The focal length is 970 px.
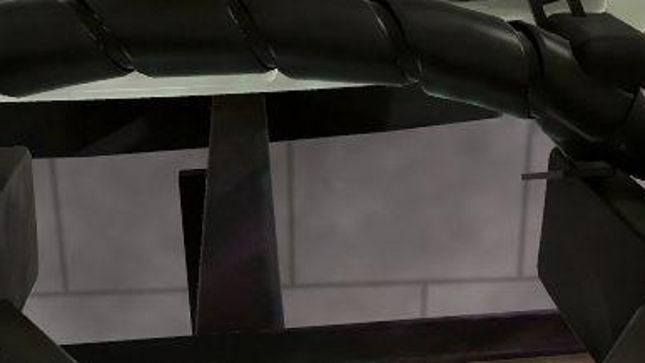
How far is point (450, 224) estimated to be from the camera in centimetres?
130.8

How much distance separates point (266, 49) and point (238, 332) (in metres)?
0.497

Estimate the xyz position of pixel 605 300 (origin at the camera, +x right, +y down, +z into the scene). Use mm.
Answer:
(36, 15, 127)

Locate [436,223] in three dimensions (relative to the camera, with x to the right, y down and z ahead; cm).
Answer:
(15.0, 5.5, 130.5)

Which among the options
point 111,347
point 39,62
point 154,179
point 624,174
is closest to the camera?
point 39,62

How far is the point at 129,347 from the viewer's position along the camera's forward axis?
59.0cm

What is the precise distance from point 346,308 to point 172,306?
0.237m

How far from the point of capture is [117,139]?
42.45 inches

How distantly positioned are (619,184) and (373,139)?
1122mm

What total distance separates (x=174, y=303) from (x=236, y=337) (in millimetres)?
742

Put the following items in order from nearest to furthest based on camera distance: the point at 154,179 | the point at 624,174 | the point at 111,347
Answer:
1. the point at 624,174
2. the point at 111,347
3. the point at 154,179

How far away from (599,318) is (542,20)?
0.130ft

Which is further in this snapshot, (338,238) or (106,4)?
(338,238)

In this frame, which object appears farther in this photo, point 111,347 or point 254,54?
point 111,347

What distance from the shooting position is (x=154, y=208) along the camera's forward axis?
4.146 feet

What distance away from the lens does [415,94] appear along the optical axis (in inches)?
43.12

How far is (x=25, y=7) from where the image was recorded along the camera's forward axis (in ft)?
0.370

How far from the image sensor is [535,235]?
132.3 centimetres

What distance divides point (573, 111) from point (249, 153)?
76.6 cm

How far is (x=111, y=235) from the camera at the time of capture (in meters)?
1.273

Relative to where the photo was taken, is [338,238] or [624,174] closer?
[624,174]

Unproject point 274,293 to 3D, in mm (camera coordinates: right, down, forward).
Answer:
(-32, 74, 648)

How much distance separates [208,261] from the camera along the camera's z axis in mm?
692
